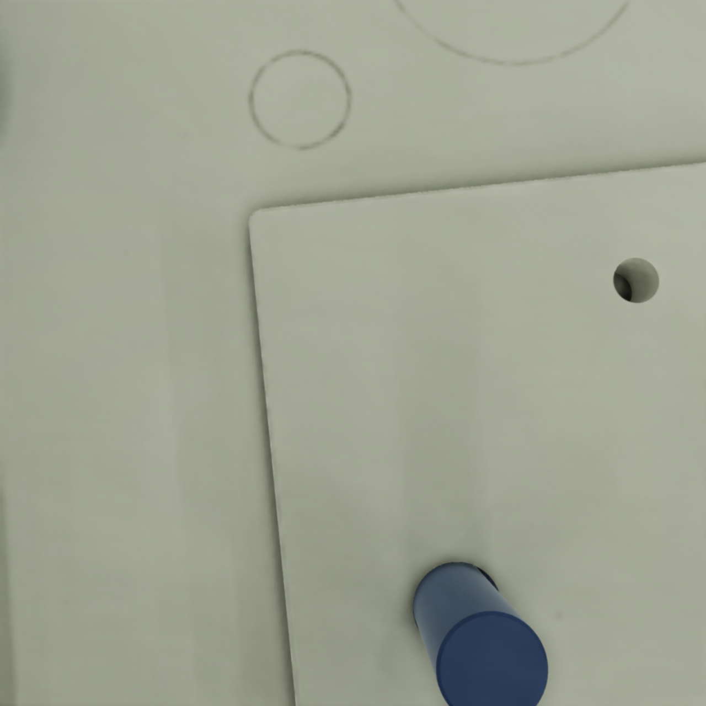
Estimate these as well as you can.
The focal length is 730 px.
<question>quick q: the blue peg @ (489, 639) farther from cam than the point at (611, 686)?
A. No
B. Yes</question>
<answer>A</answer>
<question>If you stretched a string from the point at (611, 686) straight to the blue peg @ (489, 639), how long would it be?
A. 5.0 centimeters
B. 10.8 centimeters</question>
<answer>A</answer>
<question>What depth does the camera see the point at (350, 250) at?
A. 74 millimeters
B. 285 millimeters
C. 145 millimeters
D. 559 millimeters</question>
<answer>C</answer>
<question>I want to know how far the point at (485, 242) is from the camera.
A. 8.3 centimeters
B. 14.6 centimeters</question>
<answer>B</answer>
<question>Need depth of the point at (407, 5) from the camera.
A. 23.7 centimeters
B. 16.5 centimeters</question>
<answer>B</answer>
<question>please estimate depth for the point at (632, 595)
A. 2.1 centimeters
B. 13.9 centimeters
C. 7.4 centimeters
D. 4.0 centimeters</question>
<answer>B</answer>
